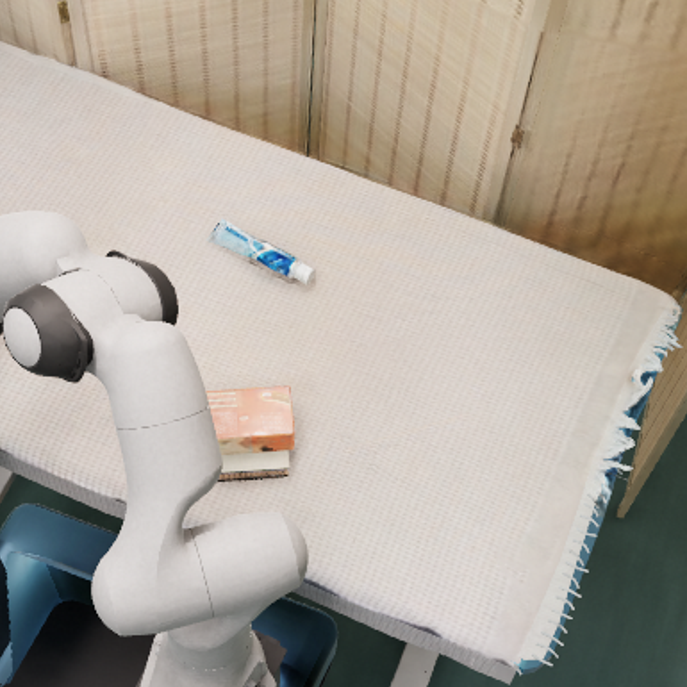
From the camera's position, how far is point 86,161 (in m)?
2.21

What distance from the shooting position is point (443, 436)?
76.33 inches

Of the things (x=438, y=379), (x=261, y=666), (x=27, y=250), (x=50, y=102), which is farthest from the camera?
(x=50, y=102)

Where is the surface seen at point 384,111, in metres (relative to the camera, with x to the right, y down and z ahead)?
(0.076, -0.427, 2.337)

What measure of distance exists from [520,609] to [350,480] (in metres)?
0.32

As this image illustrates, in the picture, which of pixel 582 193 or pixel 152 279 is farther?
pixel 582 193

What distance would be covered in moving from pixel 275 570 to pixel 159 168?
1.02 m

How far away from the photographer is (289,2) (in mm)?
2255

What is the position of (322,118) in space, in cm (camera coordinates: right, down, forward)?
(-4.3, -43.8, 247.4)

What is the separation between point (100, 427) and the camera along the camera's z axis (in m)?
1.92

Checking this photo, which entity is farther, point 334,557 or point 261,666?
point 334,557

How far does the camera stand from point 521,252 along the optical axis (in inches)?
84.48

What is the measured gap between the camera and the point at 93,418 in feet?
6.32

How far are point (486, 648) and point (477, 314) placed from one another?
58.1 cm

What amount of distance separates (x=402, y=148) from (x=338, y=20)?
0.885 feet

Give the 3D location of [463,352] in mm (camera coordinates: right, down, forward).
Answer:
(195, 16, 2027)

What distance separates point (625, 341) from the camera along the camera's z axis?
2.05m

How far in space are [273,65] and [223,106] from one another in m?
0.15

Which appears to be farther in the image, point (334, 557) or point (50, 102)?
point (50, 102)

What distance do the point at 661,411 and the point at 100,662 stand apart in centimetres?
124.9

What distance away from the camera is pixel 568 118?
7.080 ft

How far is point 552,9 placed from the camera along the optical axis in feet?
6.31

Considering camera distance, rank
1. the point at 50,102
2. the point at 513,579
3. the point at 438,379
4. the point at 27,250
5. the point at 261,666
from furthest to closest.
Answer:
1. the point at 50,102
2. the point at 438,379
3. the point at 513,579
4. the point at 261,666
5. the point at 27,250
